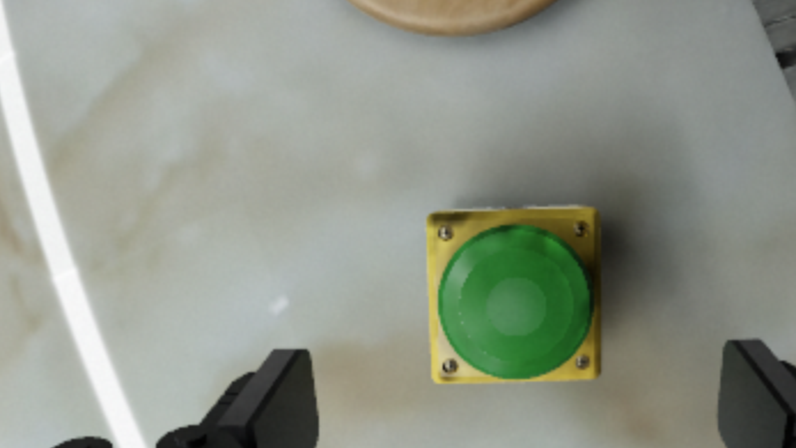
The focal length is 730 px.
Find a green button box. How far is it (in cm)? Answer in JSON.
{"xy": [537, 329], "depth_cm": 27.2}
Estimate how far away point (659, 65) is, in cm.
34.4
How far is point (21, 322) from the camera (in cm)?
37.0
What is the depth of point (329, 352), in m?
0.366
